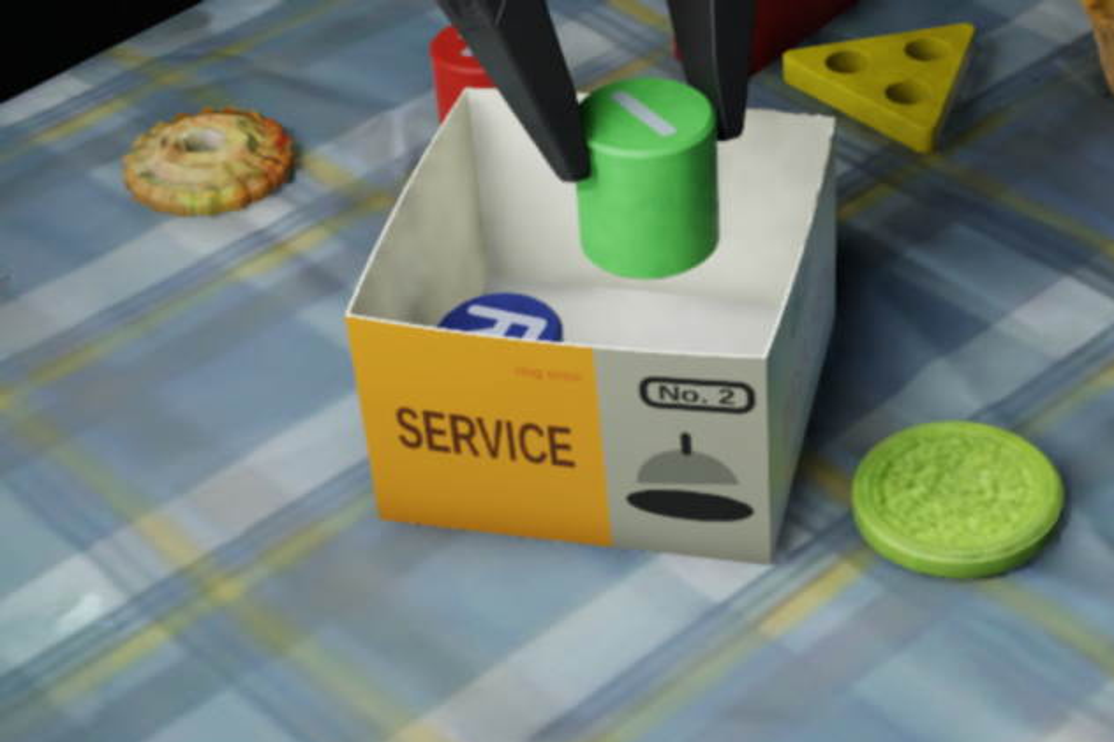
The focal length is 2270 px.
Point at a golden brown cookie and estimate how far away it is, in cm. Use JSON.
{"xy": [168, 170], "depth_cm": 58.4}
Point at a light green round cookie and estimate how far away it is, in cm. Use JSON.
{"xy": [931, 474], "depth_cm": 48.5}
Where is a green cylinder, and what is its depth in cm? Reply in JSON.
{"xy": [672, 124], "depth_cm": 43.2}
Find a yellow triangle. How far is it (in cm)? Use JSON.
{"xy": [926, 87], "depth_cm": 60.0}
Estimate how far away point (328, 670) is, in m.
0.455
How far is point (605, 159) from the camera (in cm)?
42.7
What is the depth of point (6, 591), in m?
0.477
